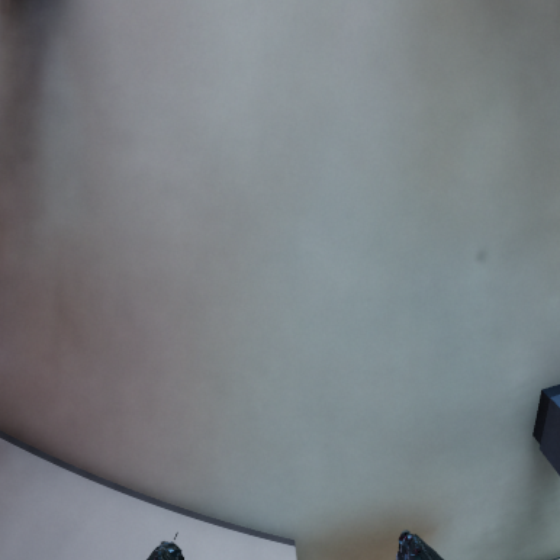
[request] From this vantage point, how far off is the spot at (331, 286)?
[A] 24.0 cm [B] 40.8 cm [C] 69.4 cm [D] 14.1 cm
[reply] A
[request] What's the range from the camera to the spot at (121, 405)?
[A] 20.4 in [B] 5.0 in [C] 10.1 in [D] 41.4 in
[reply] C
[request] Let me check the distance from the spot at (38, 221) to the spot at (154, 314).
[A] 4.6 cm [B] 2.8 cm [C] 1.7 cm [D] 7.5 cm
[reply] D
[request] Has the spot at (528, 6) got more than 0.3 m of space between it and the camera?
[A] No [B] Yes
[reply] A
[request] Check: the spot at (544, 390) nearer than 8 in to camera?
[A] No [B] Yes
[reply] A
